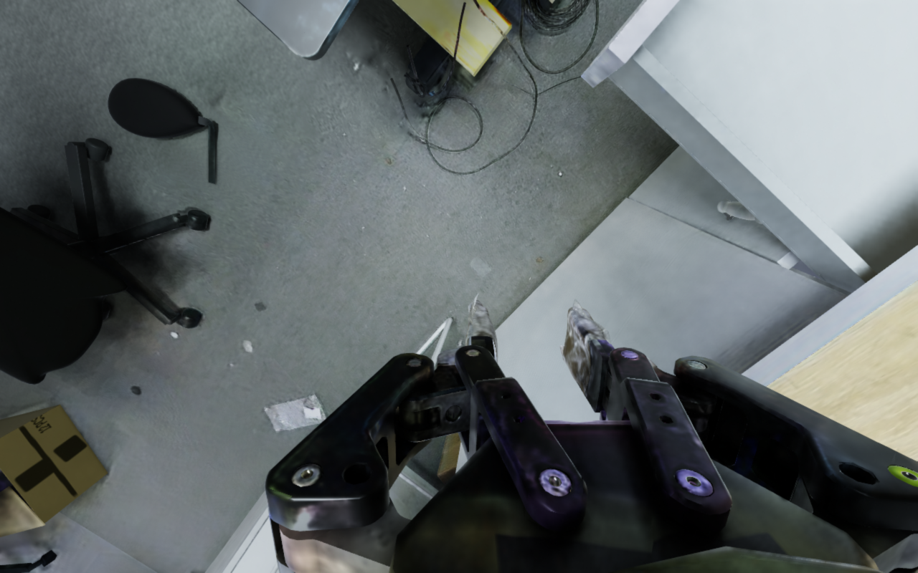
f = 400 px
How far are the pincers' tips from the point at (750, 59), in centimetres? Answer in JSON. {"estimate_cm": 38.6}
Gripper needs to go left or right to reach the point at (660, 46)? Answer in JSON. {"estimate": "right"}
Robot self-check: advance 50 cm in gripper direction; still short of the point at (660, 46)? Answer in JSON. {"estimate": false}
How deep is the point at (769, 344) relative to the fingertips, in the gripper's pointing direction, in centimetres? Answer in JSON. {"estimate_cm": 18.1}
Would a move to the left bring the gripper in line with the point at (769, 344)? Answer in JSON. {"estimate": false}
